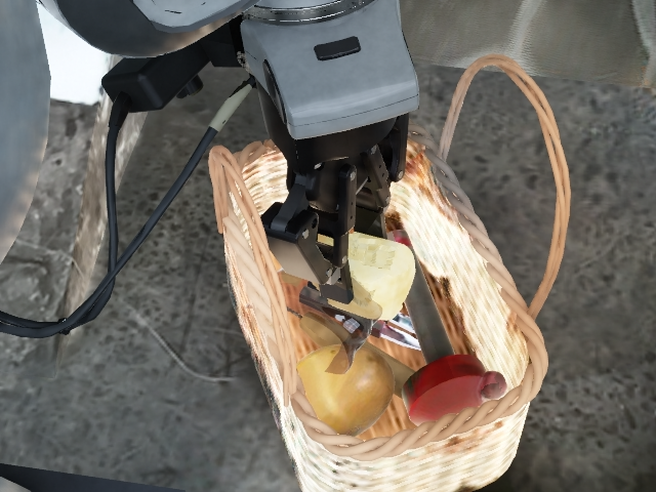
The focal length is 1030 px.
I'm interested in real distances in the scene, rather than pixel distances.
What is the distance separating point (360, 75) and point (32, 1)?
0.319 metres

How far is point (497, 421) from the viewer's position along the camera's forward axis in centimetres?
57.9

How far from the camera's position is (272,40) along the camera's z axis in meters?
0.490

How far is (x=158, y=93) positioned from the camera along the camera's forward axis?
541 millimetres

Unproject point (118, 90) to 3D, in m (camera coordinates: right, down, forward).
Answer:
(-0.112, -0.083, 0.550)

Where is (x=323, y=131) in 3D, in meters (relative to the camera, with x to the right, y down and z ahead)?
(-0.002, -0.053, 0.480)

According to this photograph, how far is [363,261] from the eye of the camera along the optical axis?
652 millimetres

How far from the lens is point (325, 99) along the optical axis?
47.2 cm

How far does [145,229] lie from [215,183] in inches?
3.12

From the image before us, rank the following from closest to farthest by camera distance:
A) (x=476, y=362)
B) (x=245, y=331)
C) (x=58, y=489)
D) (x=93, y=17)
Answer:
(x=93, y=17)
(x=58, y=489)
(x=476, y=362)
(x=245, y=331)

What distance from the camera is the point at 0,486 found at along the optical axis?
1.349 feet

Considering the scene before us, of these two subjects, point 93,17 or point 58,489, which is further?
point 58,489

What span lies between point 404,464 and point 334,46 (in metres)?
0.241

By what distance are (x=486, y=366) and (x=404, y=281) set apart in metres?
0.090

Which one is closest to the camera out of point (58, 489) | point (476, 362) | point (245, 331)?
point (58, 489)

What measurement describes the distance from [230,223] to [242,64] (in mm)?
130

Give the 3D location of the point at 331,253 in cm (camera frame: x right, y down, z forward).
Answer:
(0.2, 0.5, 61.4)

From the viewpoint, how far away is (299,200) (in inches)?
22.44

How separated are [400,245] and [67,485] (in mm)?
270

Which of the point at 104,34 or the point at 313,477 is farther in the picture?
the point at 313,477

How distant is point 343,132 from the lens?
54.5 centimetres

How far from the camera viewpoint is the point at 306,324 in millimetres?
710

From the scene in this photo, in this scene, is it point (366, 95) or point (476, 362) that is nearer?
point (366, 95)
